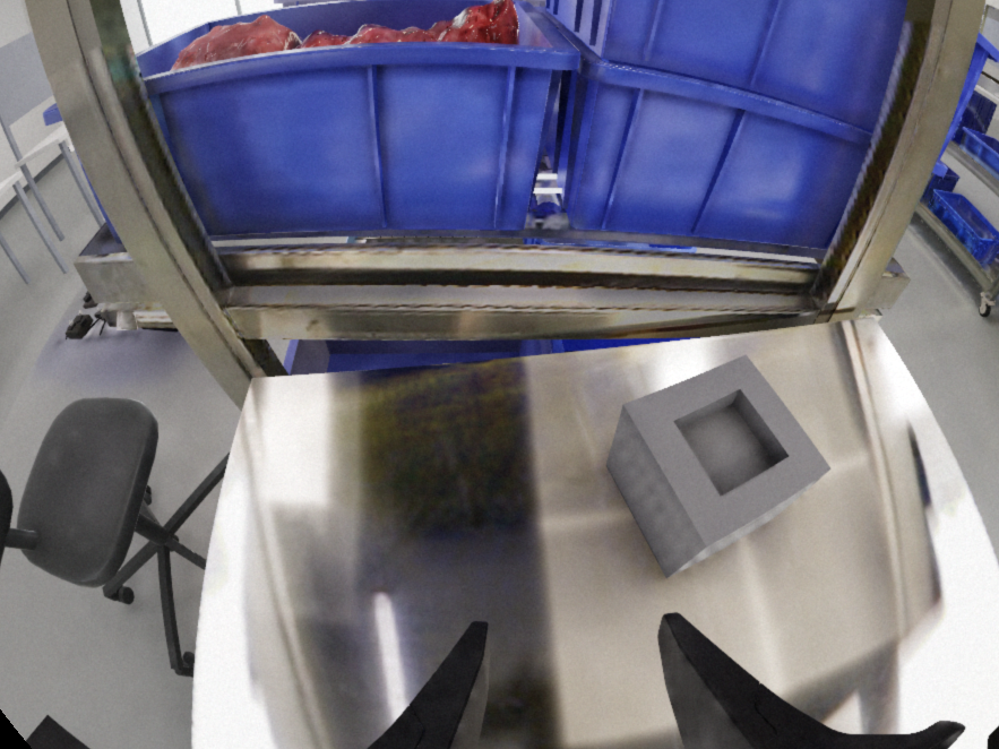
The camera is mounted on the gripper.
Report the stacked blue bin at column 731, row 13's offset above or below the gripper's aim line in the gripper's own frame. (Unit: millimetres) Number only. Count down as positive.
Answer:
-286
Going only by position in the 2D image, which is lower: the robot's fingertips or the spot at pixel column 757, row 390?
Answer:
the robot's fingertips
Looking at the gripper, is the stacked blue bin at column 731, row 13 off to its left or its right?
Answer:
right
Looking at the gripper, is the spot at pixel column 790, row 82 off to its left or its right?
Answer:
right
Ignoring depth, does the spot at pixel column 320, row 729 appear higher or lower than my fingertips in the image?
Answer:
lower
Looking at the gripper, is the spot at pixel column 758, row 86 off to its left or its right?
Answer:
right
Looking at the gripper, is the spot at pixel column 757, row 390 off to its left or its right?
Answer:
right
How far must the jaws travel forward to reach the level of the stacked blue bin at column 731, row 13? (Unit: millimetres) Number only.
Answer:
227
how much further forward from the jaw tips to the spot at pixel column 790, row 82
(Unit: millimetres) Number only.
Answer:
264
